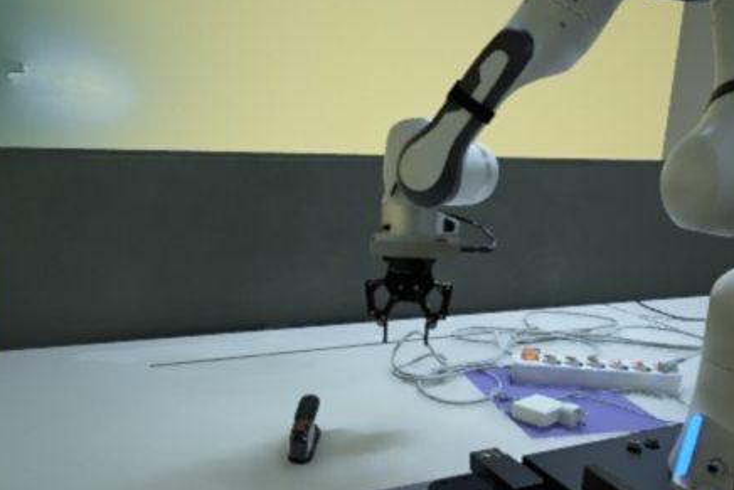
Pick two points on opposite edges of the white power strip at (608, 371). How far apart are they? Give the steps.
True span ≈ 33.2 cm
Endpoints: (501, 363), (683, 378)
Span in pixels = √((683 − 501)² + (378 − 363)²) = 183 px
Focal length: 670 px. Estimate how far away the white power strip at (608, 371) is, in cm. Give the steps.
Distance from the camera = focal length × true span / span in pixels = 670 × 33.2 / 183 = 121.6 cm
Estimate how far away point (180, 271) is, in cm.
146.0
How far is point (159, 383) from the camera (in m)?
1.231
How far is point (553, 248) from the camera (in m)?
1.808
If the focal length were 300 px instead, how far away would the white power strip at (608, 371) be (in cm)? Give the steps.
Distance from the camera = focal length × true span / span in pixels = 300 × 33.2 / 183 = 54.4 cm
